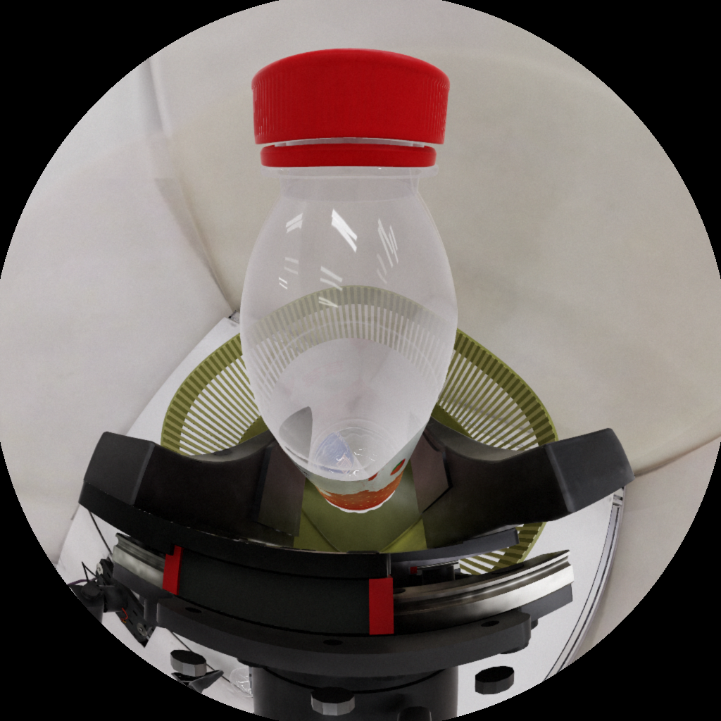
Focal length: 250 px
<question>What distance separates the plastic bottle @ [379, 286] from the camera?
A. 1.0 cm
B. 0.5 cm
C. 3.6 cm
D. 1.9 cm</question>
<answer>C.</answer>
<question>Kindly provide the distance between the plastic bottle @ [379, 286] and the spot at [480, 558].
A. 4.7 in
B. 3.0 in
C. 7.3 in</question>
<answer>C.</answer>
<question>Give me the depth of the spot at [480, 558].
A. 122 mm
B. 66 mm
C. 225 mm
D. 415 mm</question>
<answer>A.</answer>
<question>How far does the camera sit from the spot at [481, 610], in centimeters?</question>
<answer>2.0 cm</answer>
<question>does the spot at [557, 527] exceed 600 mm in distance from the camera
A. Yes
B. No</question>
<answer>B.</answer>
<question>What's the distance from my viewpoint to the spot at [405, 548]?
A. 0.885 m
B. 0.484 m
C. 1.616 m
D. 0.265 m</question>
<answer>D.</answer>
